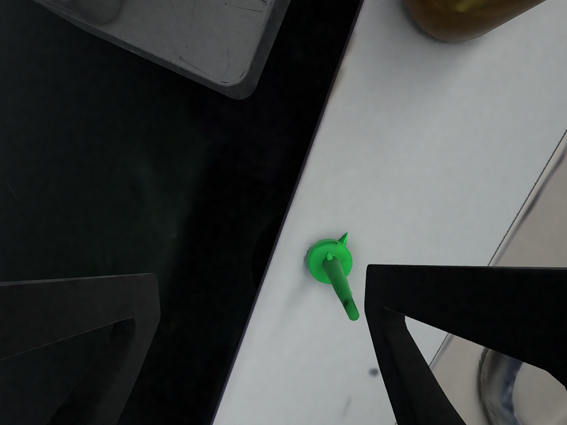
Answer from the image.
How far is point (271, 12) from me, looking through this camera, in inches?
24in.

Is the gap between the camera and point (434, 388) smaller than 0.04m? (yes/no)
No.

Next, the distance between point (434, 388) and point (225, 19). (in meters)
0.71m.

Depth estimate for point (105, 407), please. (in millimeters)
64mm.

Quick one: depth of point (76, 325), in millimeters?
56mm.

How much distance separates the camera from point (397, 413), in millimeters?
65mm.

